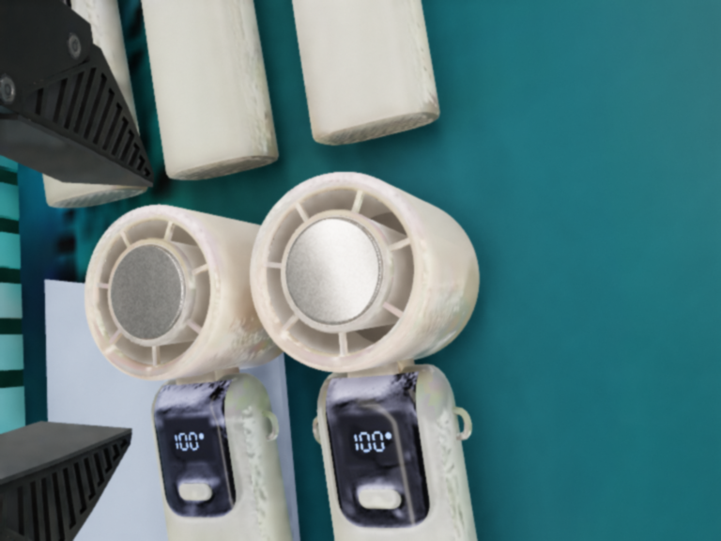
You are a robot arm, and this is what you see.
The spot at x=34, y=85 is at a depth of 13.2 cm.
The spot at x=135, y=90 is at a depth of 29.6 cm.
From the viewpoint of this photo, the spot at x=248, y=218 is 26.5 cm away.
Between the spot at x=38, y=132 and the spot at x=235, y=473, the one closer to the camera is the spot at x=38, y=132.
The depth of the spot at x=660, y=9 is 20.8 cm.
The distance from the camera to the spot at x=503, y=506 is 21.5 cm.
